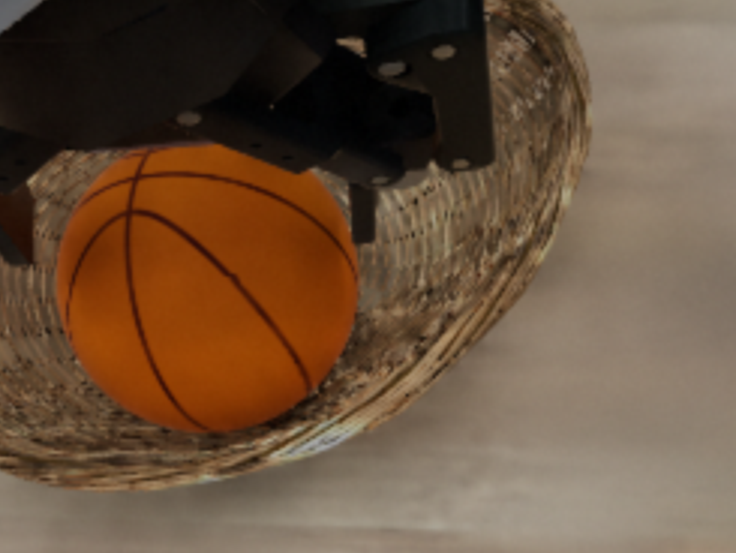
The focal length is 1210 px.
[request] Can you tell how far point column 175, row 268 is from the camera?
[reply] 12.4in from the camera.
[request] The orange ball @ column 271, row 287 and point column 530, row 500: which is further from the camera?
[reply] Point column 530, row 500, it's more distant.
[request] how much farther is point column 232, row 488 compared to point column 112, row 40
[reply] by 8.2in
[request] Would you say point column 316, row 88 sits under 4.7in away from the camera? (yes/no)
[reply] No.
